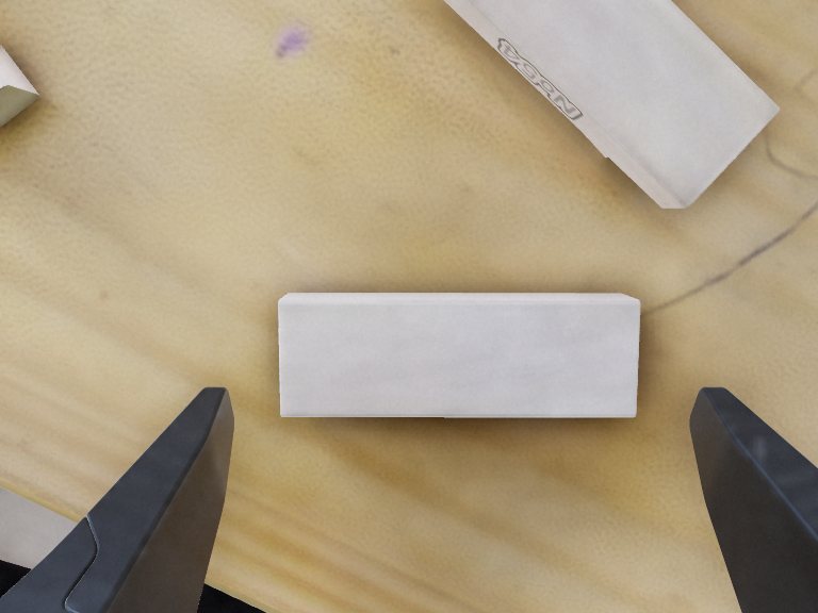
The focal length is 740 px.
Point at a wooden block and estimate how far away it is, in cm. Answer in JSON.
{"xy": [504, 349], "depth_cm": 15.5}
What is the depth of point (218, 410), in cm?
12.9
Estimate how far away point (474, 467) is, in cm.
17.3
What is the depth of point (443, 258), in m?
0.167
